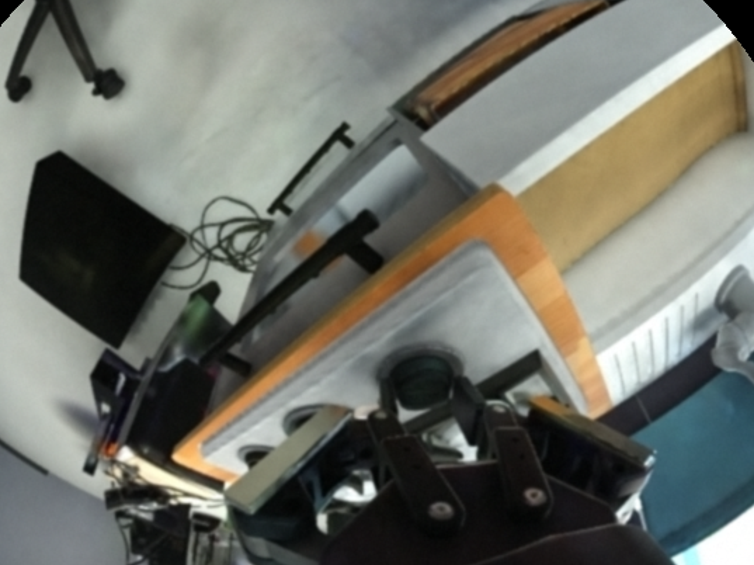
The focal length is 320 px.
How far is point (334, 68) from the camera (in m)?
0.485
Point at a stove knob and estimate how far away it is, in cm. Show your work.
Location: (431, 380)
Edge pixels: (421, 355), (421, 410)
Size in the image = 410 - 355 = 55 px
Actual size ≈ 2.8 cm
Depth = focal length * actual size / size in the image = 320 * 2.8 / 55 = 16.3 cm
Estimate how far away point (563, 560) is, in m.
0.030
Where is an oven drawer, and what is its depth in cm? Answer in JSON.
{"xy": [350, 145], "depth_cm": 45.3}
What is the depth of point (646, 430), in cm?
19.7
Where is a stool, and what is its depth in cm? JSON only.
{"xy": [110, 82], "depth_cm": 38.7}
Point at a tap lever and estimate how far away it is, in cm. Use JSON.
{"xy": [728, 357], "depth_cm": 13.0}
